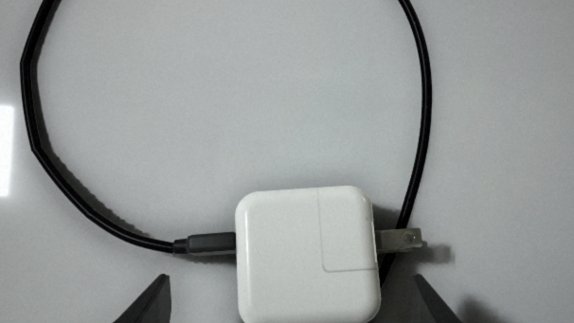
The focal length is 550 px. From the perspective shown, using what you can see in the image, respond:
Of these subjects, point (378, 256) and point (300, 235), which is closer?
point (300, 235)

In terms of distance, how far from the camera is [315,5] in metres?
0.222

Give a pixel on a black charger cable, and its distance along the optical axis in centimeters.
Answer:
(62,181), 20.4 centimeters

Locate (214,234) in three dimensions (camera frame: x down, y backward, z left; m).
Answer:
(0.025, -0.186, 0.024)

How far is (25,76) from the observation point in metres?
0.216

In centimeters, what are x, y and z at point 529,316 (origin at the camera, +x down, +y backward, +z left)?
(5.6, -19.6, -8.7)

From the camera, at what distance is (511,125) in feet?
0.686

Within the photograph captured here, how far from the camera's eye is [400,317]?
0.198 m

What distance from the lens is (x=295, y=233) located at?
17.7 cm

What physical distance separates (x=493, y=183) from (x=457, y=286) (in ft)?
0.134

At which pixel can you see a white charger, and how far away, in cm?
(287, 262), 17.5 cm

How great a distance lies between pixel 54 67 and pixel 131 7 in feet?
0.126

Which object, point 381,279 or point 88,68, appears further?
point 88,68

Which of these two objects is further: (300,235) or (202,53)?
(202,53)

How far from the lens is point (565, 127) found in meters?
0.208

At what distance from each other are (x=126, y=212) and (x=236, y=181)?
0.043 metres

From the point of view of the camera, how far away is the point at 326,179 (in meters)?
0.209

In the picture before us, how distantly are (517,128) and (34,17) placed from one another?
0.638 feet

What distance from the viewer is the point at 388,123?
0.212m
